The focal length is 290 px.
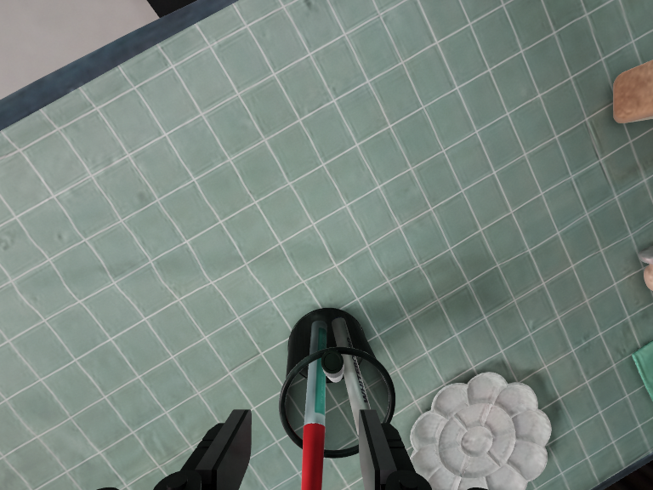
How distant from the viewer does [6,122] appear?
0.256 m

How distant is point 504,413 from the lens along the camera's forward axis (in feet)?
1.122

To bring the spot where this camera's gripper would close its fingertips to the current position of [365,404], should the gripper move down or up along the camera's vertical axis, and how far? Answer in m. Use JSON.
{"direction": "down", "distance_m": 0.050}

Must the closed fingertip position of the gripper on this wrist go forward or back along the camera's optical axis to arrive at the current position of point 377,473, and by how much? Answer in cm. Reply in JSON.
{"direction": "back", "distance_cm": 3.2}

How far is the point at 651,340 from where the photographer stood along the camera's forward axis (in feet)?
1.148

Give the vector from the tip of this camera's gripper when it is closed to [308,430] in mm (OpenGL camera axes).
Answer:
(-5, -61, -100)

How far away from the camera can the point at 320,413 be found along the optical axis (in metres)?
0.227

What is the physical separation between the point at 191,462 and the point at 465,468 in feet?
1.244

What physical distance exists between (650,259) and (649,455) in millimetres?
276

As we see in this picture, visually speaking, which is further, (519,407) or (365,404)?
(519,407)

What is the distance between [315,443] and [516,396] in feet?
0.892

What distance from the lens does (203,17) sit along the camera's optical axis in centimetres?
26.1

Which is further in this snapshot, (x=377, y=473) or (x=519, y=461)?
(x=519, y=461)

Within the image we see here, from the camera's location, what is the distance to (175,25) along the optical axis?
0.260 meters

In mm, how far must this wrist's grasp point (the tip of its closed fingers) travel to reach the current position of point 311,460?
111

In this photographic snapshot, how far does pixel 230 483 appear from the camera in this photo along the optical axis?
97 mm

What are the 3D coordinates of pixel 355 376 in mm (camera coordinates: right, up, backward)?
(25, -114, -249)

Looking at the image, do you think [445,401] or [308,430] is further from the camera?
[445,401]

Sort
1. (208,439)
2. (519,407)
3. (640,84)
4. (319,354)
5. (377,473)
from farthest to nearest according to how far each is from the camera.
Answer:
(519,407), (640,84), (319,354), (208,439), (377,473)

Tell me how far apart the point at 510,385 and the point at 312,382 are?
0.826 ft

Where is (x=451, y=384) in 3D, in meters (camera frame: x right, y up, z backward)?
(0.138, -0.154, -0.318)

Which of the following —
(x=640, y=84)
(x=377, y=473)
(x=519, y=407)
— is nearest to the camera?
(x=377, y=473)

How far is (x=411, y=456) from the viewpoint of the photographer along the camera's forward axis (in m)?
0.324

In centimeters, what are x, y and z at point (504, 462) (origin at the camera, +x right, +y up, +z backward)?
(21.5, -26.2, -34.6)

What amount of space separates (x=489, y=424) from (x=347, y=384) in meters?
0.221

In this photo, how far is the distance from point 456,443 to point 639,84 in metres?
0.424

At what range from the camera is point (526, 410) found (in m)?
0.337
